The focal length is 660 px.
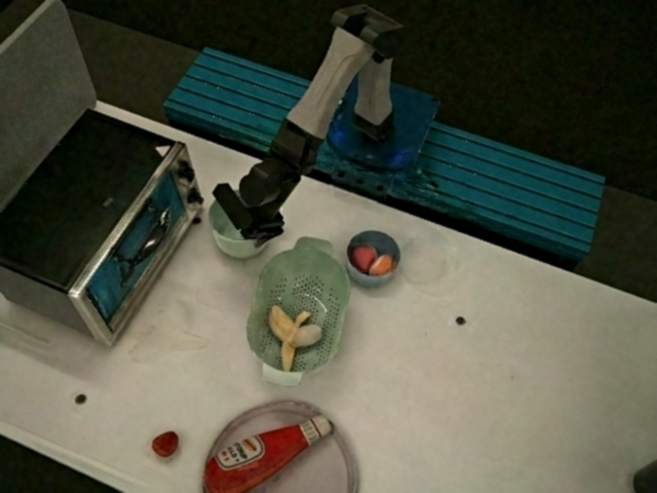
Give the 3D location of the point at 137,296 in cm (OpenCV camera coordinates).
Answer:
(-38.0, 9.9, 130.9)

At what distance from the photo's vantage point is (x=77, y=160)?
126.3 centimetres

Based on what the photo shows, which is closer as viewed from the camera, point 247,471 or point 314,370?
point 247,471

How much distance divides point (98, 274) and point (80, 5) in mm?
1914

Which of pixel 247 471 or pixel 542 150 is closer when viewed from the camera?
pixel 247 471

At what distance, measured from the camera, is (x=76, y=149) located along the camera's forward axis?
127.7 centimetres

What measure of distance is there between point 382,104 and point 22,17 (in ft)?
6.29

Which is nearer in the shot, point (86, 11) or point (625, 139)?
point (625, 139)

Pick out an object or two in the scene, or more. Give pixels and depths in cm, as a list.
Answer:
- green strainer (310,250): 131.3 cm
- toaster oven (126,228): 119.0 cm
- strawberry (159,444): 115.5 cm

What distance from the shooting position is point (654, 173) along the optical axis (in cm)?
234.4

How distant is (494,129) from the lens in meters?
2.41

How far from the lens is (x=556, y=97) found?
251.8 centimetres

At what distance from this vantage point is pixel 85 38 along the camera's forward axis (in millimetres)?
2557

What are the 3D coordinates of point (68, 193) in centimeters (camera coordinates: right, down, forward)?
(-48.2, -9.8, 122.2)

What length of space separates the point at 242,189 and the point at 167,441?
460mm

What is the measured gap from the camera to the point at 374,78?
125.8 cm

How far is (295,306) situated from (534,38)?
1883 millimetres

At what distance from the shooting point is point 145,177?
1.25m
